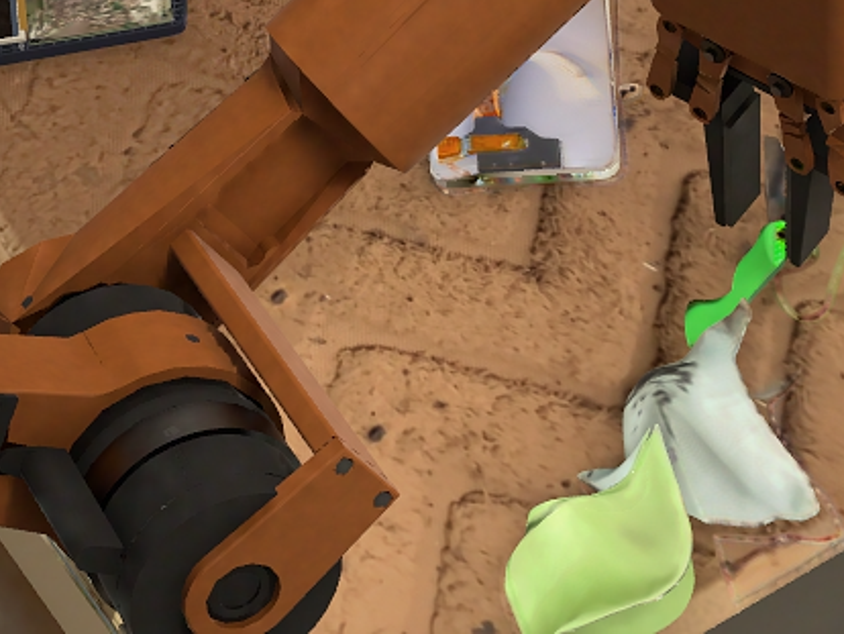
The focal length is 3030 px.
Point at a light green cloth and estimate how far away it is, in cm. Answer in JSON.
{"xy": [616, 547], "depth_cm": 109.0}
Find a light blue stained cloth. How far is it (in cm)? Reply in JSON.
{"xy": [755, 476], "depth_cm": 111.0}
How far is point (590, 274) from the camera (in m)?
1.18
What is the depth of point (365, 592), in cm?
110.3
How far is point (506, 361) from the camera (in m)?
1.16
